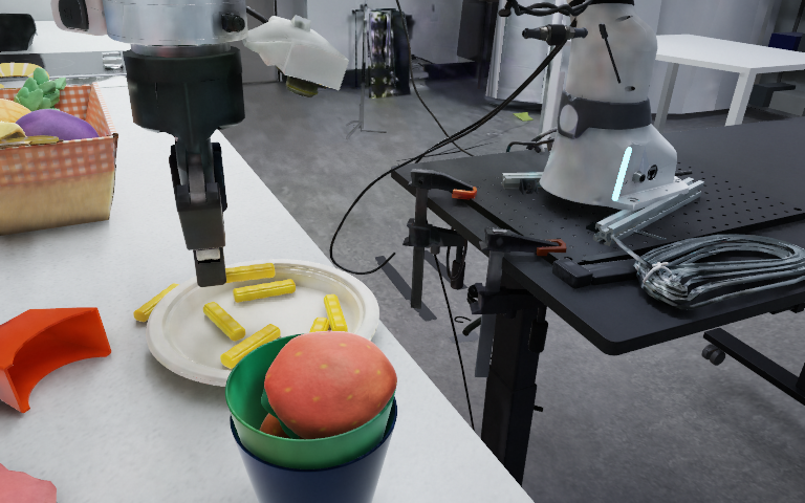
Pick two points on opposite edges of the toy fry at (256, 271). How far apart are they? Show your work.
Actual span ≈ 3.7 cm
Edges: (226, 275), (274, 269)
Span in the image = √((274 − 226)² + (275 − 269)²) = 48 px
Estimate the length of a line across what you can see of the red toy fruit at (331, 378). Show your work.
Actual span ≈ 5.7 cm
Edges: (282, 428), (370, 340)
Span in the image = √((370 − 282)² + (428 − 340)²) = 124 px
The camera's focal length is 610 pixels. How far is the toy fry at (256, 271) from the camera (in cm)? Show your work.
Distance from the camera = focal length × actual span ÷ span in the image = 610 × 3.7 ÷ 48 = 47.0 cm
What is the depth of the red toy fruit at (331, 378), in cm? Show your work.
Distance from the camera = focal length × actual span ÷ span in the image = 610 × 5.7 ÷ 124 = 28.0 cm
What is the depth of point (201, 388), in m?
0.427
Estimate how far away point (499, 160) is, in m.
1.127
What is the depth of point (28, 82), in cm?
75.0
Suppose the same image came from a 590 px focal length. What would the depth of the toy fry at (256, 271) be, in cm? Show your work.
Distance from the camera = focal length × actual span ÷ span in the image = 590 × 3.7 ÷ 48 = 45.5 cm
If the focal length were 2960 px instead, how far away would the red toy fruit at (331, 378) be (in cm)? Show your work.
Distance from the camera = focal length × actual span ÷ span in the image = 2960 × 5.7 ÷ 124 = 136.1 cm
